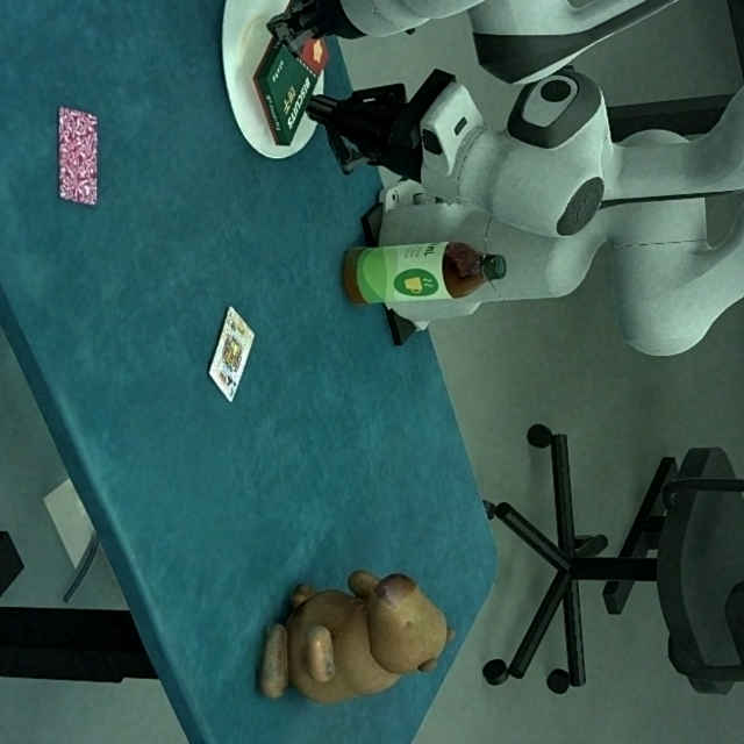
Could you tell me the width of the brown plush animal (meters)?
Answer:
0.12 m.
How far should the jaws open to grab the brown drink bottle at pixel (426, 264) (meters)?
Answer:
0.06 m.
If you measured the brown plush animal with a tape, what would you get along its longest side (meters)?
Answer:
0.20 m.
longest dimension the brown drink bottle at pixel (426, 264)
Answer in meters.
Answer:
0.17 m.
